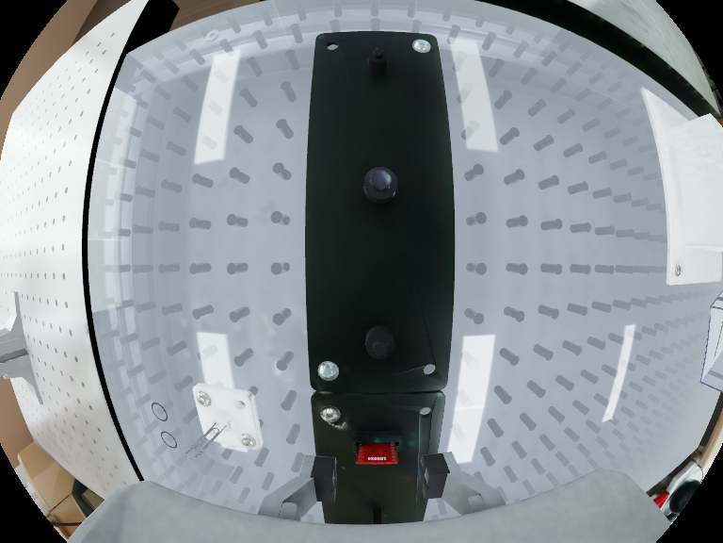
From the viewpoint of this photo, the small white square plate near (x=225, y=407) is thirteen centimetres away.
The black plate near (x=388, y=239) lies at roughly twelve centimetres from the camera.
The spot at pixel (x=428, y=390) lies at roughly thirteen centimetres from the camera.
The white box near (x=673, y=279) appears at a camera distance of twelve centimetres.
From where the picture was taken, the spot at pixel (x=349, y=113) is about twelve centimetres away.
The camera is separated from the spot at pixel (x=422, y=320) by thirteen centimetres.
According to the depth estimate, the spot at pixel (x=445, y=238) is twelve centimetres from the camera.
